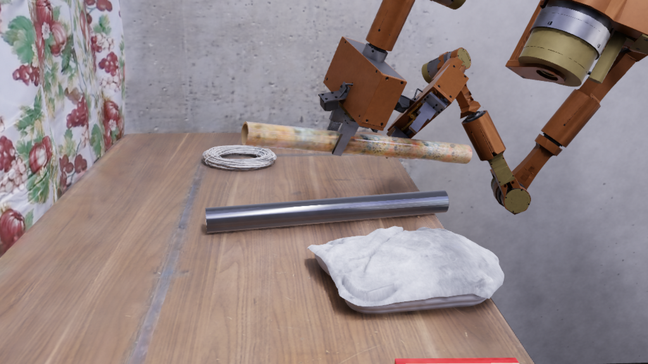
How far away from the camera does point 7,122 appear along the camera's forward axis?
91.2 centimetres

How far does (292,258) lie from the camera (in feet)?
2.869

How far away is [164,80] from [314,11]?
46.1 centimetres

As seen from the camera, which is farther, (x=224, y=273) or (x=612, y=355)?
(x=612, y=355)

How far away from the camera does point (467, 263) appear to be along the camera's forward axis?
759mm

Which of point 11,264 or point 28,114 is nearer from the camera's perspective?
point 11,264

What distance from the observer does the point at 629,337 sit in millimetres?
1928

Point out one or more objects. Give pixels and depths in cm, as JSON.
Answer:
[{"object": "wrinkled grey cloth", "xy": [359, 276], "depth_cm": 74.7}, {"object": "long mottled tube", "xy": [408, 145], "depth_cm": 93.7}, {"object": "coiled cord", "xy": [221, 162], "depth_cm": 126.9}, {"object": "shiny dark grey cylinder", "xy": [276, 210], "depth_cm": 96.1}]

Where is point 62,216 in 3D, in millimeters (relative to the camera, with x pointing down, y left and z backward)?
(64, 487, -1015)

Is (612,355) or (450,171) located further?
(612,355)

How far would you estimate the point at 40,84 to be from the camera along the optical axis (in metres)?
0.997

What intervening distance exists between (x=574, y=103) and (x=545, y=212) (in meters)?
0.646

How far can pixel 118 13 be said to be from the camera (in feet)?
4.661

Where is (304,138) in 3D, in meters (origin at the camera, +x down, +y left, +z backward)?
(-0.068, 0.030, -0.850)

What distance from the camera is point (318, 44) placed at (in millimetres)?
1522

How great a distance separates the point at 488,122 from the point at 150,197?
0.716m

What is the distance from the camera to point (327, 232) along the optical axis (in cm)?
96.7

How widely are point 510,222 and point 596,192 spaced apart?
0.925ft
